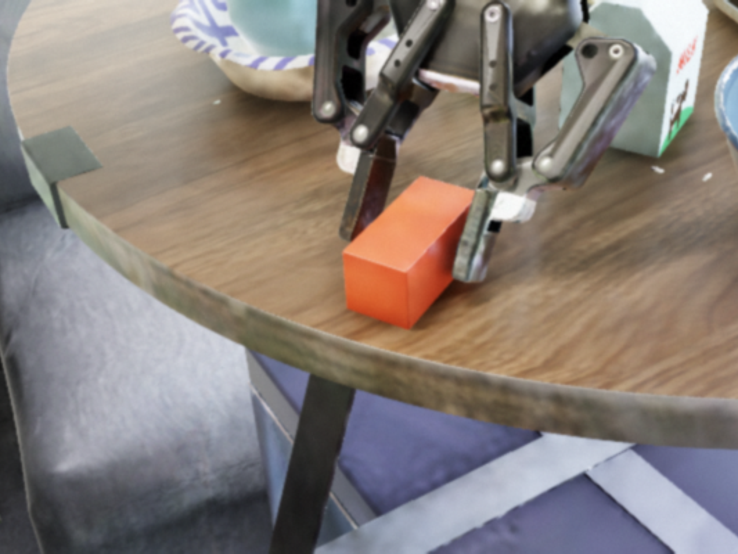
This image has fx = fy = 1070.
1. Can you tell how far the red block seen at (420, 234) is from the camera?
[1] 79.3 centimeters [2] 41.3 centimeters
2
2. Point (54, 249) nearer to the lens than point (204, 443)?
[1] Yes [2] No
2
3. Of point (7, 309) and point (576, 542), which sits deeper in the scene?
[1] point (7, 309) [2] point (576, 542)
1
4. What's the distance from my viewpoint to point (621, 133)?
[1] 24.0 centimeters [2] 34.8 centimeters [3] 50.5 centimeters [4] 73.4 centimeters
3
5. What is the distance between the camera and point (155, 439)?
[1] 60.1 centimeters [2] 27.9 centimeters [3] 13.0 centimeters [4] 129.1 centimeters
4
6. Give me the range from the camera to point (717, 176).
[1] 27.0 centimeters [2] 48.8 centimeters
2
